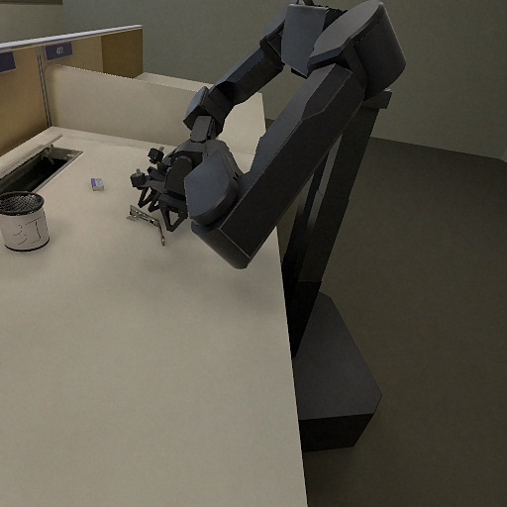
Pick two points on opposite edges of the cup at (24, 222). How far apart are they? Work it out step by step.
Real size: about 12.6 cm
Edges: (24, 191), (24, 251)
Apparent size = 251 - 191 = 60 px
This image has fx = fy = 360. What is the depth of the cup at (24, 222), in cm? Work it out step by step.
Distance = focal length * real size / apparent size = 360 * 12.6 / 60 = 75.6 cm
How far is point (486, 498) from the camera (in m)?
1.22
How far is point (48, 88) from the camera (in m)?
1.27
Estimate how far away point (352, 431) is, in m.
1.18
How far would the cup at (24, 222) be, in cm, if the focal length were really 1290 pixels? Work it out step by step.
Distance = focal length * real size / apparent size = 1290 * 12.6 / 60 = 270.9 cm
